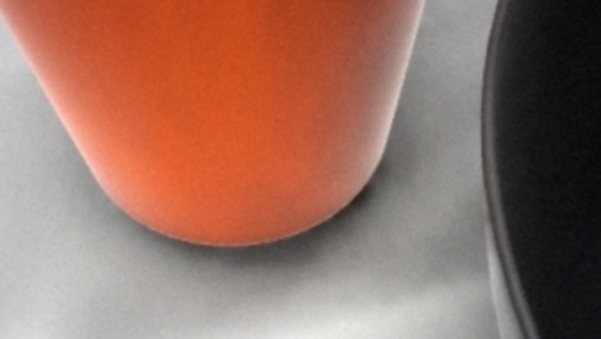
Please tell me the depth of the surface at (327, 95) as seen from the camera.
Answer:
5.4 in.
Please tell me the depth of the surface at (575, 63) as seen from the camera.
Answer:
5.8 in.
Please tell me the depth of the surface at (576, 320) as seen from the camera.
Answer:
5.6 in.
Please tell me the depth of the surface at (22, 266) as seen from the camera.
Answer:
6.8 in.
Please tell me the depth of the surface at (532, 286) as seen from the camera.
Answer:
5.2 in.
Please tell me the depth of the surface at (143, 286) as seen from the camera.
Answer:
6.6 in.
